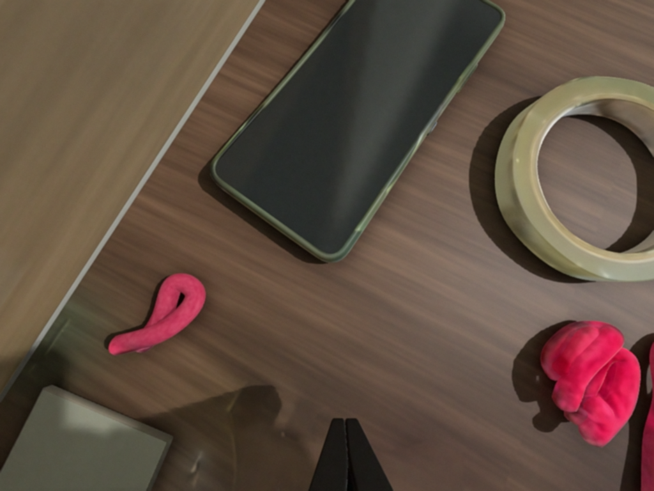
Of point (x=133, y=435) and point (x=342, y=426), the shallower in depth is point (x=342, y=426).
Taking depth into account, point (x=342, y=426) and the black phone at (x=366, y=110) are 0.133 m apart.
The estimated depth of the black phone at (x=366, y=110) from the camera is 0.128 m.
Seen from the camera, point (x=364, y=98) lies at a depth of 0.129 m.
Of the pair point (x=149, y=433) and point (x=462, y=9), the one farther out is point (x=462, y=9).
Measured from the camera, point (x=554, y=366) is 0.111 m away.
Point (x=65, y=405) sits 0.112 m from the camera.
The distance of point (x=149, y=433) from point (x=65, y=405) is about 0.039 m.
